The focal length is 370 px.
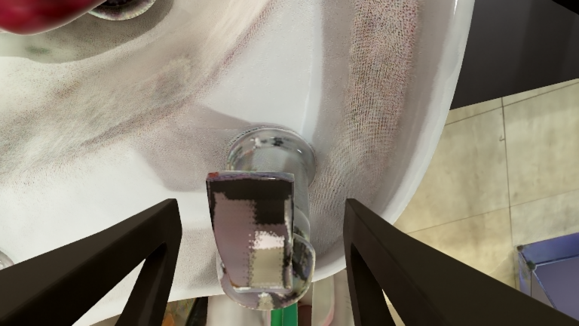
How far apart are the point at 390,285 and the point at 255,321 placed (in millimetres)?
636

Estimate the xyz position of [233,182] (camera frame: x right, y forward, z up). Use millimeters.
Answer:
(-14, 96, -5)

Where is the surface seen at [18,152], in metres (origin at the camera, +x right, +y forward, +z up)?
(-0.197, 0.271, 0.008)

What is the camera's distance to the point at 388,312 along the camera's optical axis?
99mm

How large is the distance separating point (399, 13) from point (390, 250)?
100 mm

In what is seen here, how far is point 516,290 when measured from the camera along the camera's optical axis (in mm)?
58

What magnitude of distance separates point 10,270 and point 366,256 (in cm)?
7.2

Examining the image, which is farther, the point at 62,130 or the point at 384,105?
the point at 62,130

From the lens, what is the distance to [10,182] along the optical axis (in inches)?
9.40

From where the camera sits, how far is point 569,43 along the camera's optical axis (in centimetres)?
83.5

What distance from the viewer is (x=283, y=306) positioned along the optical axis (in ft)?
0.546

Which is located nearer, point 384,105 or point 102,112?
point 384,105

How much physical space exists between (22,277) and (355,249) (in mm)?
79

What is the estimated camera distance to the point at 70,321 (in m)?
0.065

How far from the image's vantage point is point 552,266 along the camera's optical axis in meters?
1.536

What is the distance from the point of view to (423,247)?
0.075 meters

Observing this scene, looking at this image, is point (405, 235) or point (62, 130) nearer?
point (405, 235)

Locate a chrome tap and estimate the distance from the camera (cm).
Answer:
(261, 235), 10.7 cm
